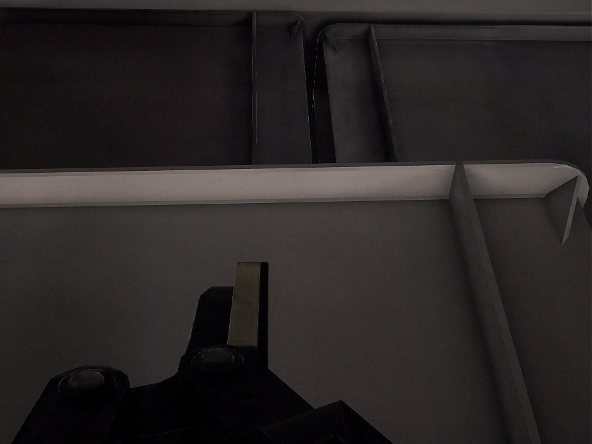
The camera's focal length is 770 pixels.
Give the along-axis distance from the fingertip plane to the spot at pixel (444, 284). 95 mm ahead.
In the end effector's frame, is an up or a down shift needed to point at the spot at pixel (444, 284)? Move the gripper down.
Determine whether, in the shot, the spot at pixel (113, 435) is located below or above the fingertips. In the shot, the spot at pixel (113, 435) is below the fingertips.
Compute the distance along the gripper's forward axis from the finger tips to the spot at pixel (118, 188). 127 mm or so.
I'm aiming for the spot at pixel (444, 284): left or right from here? right
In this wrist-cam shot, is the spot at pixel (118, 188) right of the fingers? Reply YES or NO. NO
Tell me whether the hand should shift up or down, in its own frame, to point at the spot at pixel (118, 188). It's down.
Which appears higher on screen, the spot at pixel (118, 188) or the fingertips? The spot at pixel (118, 188) is higher in the shot.
